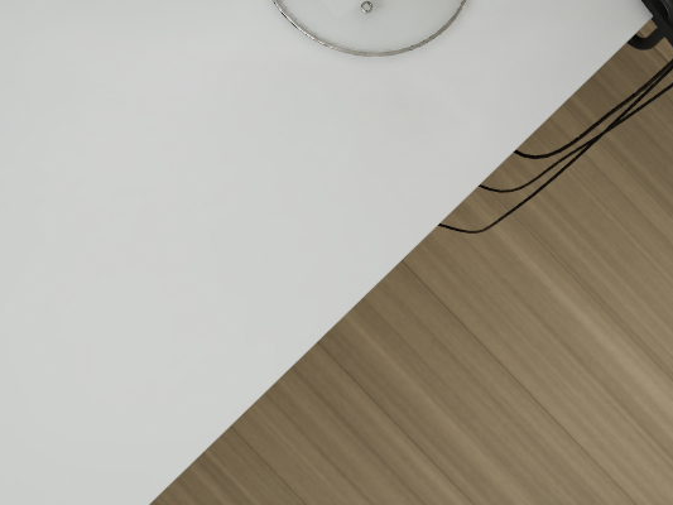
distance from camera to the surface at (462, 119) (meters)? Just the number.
1.57
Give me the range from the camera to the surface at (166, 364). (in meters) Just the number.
1.48
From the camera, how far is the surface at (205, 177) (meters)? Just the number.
1.52
